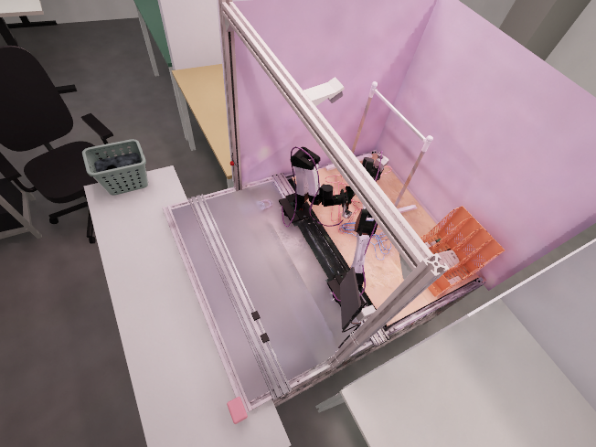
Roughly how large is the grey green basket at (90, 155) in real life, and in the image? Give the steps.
Real span: about 27.6 cm
Edge pixels: (111, 143), (121, 193)
Span in the image = sqrt((121 - 111)^2 + (193 - 143)^2) = 51 px
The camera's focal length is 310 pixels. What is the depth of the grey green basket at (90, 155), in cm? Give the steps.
Depth = focal length * real span / span in the image = 310 * 27.6 / 51 = 167.8 cm
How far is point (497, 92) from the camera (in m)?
1.44
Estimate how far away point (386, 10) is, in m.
1.45
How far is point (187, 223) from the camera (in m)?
1.74
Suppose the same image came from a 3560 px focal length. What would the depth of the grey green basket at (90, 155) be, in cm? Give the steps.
Depth = focal length * real span / span in the image = 3560 * 27.6 / 51 = 1926.6 cm
